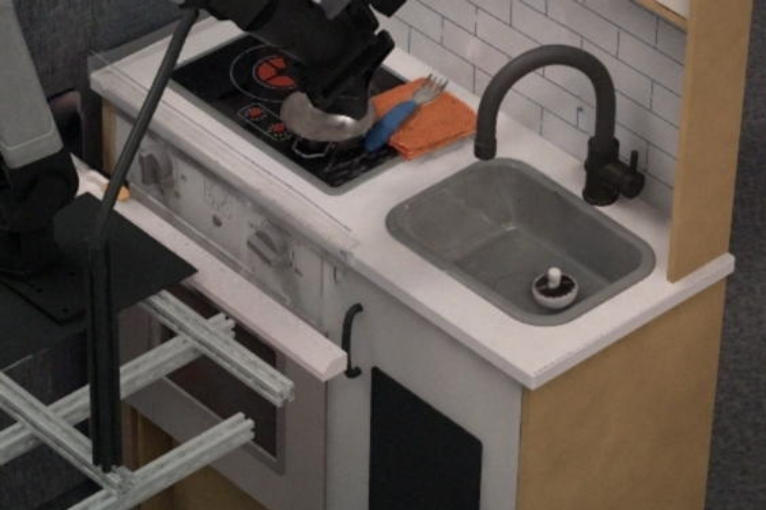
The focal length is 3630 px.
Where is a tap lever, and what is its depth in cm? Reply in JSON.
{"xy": [634, 178], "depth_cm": 359.7}
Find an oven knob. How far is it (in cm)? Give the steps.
Position in the image: (275, 244)
Opposite edges: (255, 231), (285, 261)
Span in pixels = √((285 − 255)² + (261 − 231)²) = 42 px
Real span ≈ 4.3 cm
Distance from the camera = focal length × real span ÷ span in pixels = 3630 × 4.3 ÷ 42 = 371.6 cm
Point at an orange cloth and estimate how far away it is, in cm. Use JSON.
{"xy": [427, 123], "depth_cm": 371.9}
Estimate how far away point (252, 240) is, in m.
3.661
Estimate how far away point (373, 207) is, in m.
3.623
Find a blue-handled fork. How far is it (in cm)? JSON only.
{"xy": [391, 119], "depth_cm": 370.3}
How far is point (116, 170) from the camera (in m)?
3.137
